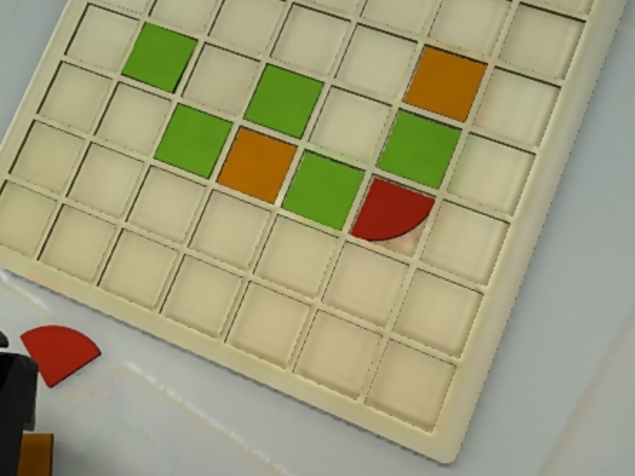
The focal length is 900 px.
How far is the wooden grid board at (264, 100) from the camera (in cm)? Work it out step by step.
Real size ≈ 22.2 cm
Opposite edges: (57, 23), (549, 206)
Size in pixels = √((549 - 57)² + (206 - 23)²) = 525 px
Distance from the camera = focal length × real size / size in pixels = 900 × 22.2 / 525 = 38.1 cm
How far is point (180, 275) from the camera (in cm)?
36.7
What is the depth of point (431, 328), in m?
0.345
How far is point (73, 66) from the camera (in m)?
0.398
